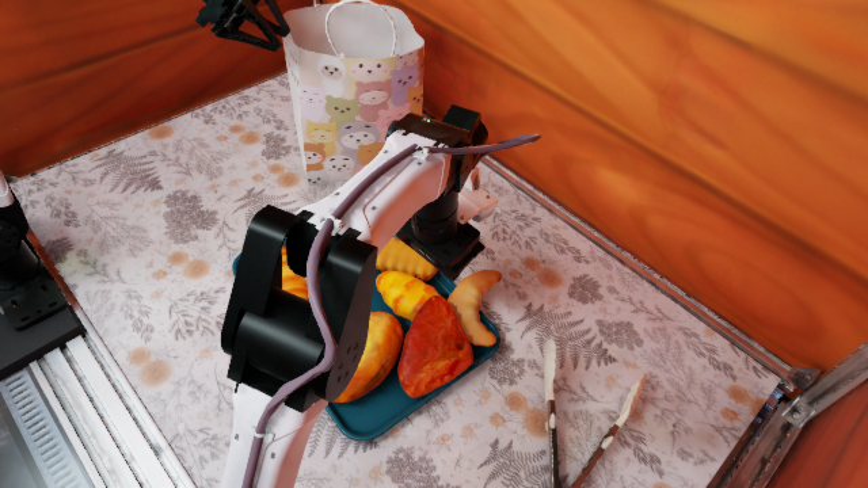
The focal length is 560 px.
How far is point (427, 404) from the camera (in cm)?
77.3
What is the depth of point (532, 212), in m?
1.02
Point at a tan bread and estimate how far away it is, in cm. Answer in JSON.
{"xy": [479, 334], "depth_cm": 81.4}
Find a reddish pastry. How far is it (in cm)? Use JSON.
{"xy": [445, 343], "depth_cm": 78.1}
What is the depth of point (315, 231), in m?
0.41
